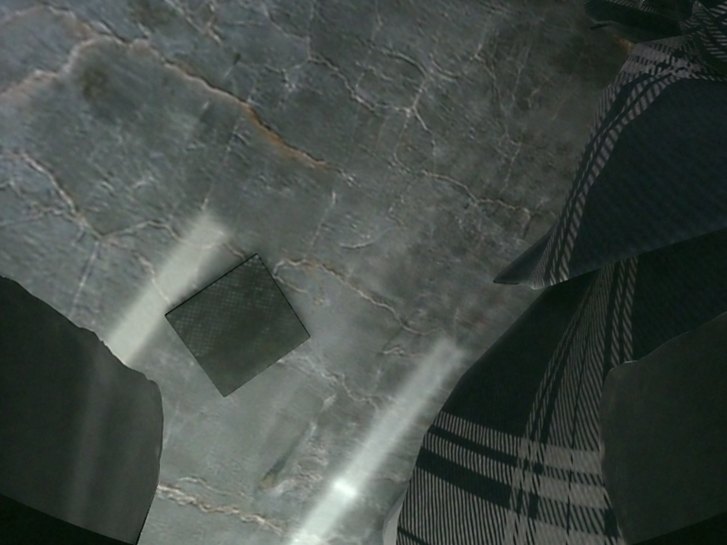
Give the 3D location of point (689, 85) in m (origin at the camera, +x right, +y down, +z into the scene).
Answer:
(0.063, -0.036, 0.163)

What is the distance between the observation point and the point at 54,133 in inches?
9.79

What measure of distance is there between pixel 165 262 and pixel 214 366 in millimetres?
40

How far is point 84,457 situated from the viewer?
0.268ft

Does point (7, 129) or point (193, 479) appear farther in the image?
point (193, 479)

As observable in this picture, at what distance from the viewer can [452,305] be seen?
0.318 meters

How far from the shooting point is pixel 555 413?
16.2cm

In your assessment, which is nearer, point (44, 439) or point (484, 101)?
point (44, 439)

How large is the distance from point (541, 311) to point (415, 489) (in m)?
0.053

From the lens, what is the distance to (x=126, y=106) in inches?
10.01

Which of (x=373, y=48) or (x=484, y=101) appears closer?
(x=373, y=48)

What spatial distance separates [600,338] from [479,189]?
16.0cm

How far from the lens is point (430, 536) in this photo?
0.178 meters

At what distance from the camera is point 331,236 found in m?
0.292

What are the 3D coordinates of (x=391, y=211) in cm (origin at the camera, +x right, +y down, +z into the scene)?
(1.0, -2.1, 29.8)

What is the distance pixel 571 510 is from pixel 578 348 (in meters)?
0.032

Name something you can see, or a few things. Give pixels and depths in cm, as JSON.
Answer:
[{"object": "small dark grey tile", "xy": [246, 337], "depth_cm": 28.7}]

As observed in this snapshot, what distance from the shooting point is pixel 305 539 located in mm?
322
